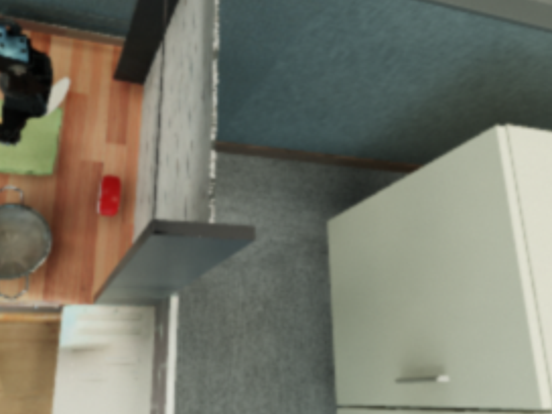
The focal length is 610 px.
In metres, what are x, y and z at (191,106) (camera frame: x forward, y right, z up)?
(0.599, -0.081, 0.100)

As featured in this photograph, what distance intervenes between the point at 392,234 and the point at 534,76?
433 mm

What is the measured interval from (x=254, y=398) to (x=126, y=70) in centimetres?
85.2

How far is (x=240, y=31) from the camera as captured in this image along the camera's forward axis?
1.03 m

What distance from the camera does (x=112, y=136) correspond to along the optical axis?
0.91 meters

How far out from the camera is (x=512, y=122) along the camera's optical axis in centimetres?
142.4

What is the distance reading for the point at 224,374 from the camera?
143.6 cm

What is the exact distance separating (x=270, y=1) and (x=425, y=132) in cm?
66.9

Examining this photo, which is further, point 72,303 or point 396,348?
point 396,348

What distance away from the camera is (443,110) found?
1.35m

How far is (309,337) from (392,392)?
0.33 meters

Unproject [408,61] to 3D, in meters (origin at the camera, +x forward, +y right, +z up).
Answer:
(1.134, 0.255, 0.277)

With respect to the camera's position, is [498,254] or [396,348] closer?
[498,254]

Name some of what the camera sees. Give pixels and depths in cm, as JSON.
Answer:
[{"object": "round metal container", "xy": [5, 238], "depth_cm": 82.4}]

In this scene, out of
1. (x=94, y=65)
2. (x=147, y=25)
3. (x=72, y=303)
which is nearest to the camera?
(x=147, y=25)

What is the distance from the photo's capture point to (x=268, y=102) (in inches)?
51.10

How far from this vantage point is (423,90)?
1251 millimetres

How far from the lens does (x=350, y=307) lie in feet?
4.70
